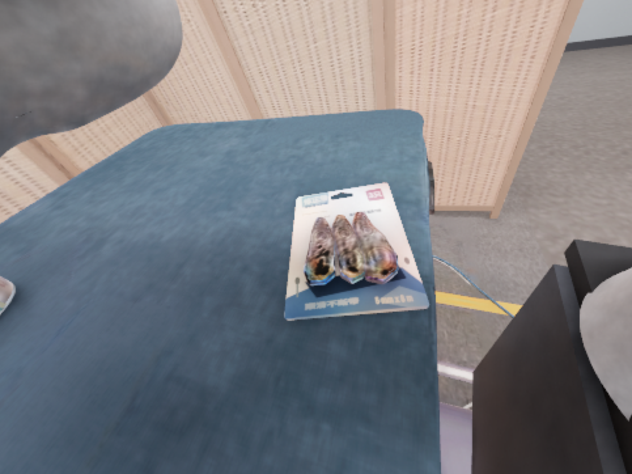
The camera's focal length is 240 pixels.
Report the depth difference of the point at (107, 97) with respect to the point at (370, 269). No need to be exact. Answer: -9 centimetres.
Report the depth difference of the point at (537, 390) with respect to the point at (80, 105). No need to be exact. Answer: 9 centimetres.
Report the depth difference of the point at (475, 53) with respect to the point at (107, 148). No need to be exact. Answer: -29 centimetres.
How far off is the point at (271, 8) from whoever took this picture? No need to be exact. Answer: 66 centimetres.
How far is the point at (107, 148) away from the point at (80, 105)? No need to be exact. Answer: 105 centimetres.
